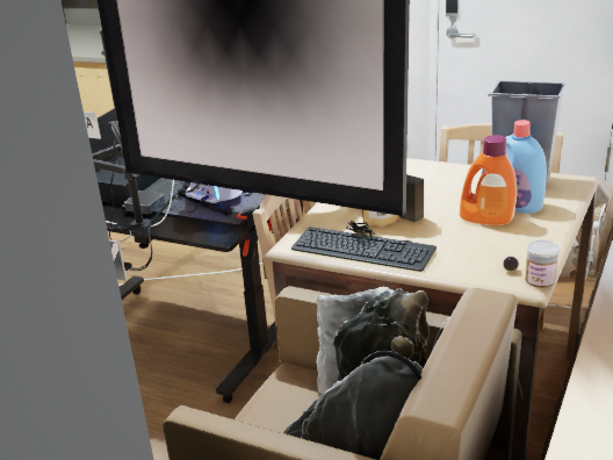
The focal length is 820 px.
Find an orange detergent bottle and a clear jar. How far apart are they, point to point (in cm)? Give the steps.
Orange detergent bottle: at (497, 209), depth ≈ 268.4 cm
Clear jar: at (536, 253), depth ≈ 232.0 cm
Gap in the image plane ≈ 15.6 cm
Depth gap = 268.4 - 232.0 = 36.4 cm
Distance = √(gap in the image plane² + depth gap²) = √(15.6² + 36.4²) = 39.6 cm
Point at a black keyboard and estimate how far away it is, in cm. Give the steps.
Position in the image: (376, 253)
Opposite edges: (298, 238), (430, 259)
Span in the image = √((430 - 298)² + (259 - 238)²) = 134 px
True span ≈ 44.5 cm
Depth = focal length · true span / span in the image = 820 · 44.5 / 134 = 272.3 cm
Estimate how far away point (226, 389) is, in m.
3.237
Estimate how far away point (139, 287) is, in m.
4.098
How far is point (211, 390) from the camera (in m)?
3.373
